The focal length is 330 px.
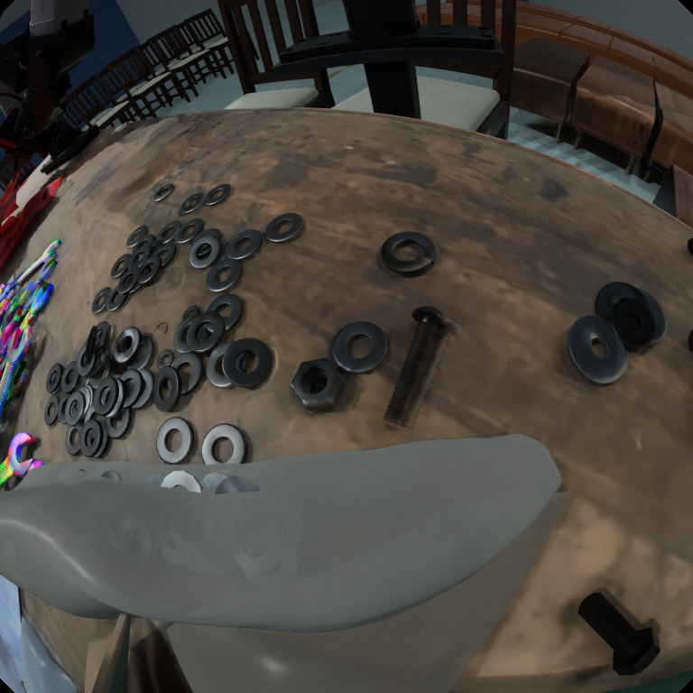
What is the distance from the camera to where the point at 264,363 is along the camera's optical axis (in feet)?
0.328

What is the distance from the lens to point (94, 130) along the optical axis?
0.375 meters

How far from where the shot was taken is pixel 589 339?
0.256 feet

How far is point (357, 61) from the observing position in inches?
8.41

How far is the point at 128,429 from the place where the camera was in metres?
0.103

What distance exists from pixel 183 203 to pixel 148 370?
0.330 ft

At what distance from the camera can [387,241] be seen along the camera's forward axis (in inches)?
4.32

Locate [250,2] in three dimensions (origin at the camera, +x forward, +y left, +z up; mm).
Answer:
(631, 319, 1141)

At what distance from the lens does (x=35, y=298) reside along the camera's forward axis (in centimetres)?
16.6

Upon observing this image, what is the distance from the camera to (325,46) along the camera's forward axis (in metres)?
0.207

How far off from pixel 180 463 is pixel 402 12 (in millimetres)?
340

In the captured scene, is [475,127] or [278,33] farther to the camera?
[278,33]

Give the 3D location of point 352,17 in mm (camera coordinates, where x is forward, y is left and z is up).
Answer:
(183, -5, 281)

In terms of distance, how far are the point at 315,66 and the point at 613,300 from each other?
30.3 centimetres

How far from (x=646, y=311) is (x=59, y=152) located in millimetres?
779

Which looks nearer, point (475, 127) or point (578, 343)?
point (578, 343)

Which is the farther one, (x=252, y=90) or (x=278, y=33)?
(x=252, y=90)
